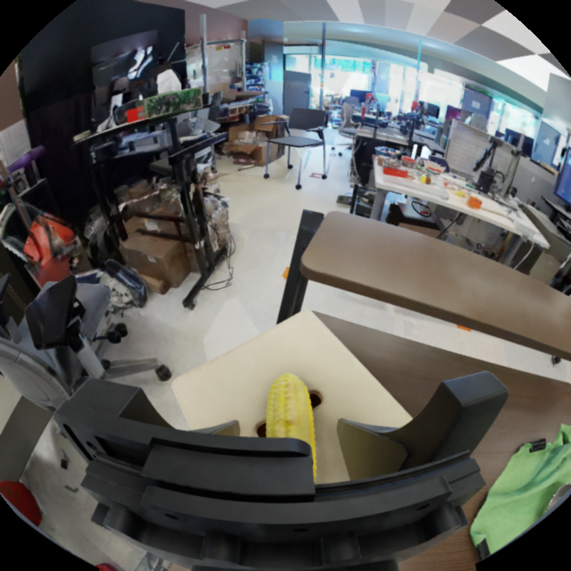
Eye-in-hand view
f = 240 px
[request] Looking at this photo, what's the depth of pixel (515, 416)? Tell me briefly.
[reply] Maybe 22.0 cm.
[request] As seen in the photo, which lies farther from the camera: pixel (209, 395) or pixel (190, 276)? Tell me briefly.
[reply] It would be pixel (190, 276).
[request] Please tell me the depth of pixel (332, 547) as seen from the camera. Tell me briefly.
[reply] Looks like 2.2 cm.
